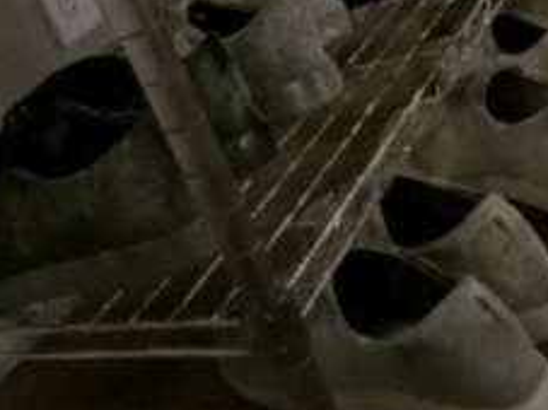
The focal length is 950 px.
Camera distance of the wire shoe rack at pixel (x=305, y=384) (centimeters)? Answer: 53.0 centimetres
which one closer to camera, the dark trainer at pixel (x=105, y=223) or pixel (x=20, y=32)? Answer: The dark trainer at pixel (x=105, y=223)
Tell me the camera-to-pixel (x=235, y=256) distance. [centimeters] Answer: 49.3 centimetres
